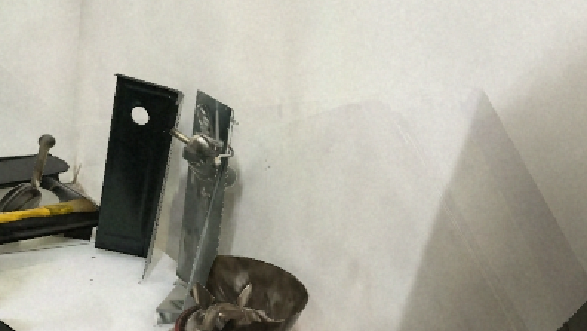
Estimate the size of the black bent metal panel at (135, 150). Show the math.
True size ≈ 24.2 cm
Edge pixels: (115, 252), (150, 81)
Size in the image = √((150 − 115)² + (252 − 81)²) = 175 px
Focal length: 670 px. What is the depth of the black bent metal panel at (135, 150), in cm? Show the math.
Distance = focal length × true size ÷ size in the image = 670 × 24.2 ÷ 175 = 92.7 cm
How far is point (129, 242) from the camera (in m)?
0.941
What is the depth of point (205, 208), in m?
0.837
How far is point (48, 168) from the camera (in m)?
0.991
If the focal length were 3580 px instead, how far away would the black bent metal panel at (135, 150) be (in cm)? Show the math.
Distance = focal length × true size ÷ size in the image = 3580 × 24.2 ÷ 175 = 495.1 cm
